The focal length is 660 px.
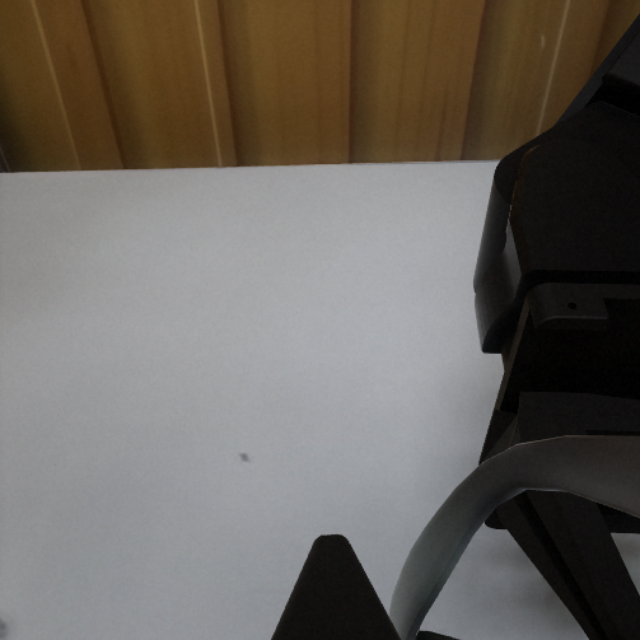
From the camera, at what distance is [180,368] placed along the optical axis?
43.7 cm

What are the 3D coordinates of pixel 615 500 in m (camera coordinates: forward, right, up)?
(0.061, 0.027, -0.017)

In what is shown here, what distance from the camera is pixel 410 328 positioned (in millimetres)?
458

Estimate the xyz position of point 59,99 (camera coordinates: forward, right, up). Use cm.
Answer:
(64.8, -25.5, 21.5)

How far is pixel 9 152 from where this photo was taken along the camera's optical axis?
2.250ft

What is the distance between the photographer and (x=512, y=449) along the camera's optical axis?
79 millimetres

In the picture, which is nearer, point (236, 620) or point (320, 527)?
point (236, 620)

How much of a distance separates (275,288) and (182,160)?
0.907ft

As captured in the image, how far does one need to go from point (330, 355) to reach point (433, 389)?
7.2cm

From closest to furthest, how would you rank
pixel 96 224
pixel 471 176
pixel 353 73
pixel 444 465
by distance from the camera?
pixel 444 465 < pixel 96 224 < pixel 471 176 < pixel 353 73

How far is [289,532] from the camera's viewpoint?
35.3 cm

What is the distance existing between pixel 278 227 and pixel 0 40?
12.60 inches

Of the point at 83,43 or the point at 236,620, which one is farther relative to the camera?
the point at 83,43

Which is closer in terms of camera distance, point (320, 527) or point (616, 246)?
point (616, 246)

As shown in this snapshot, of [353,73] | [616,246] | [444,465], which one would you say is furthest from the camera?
[353,73]

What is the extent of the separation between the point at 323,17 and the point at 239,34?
0.08 meters

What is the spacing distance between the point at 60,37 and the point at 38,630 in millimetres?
509

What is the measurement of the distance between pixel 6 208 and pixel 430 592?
0.57 meters

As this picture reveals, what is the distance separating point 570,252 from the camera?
21.6 centimetres

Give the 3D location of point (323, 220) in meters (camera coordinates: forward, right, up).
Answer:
(0.549, 0.003, 0.082)

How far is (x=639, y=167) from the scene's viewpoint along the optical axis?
0.867 feet

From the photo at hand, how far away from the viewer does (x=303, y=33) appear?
2.001ft

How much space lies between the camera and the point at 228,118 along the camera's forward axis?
66.7 cm
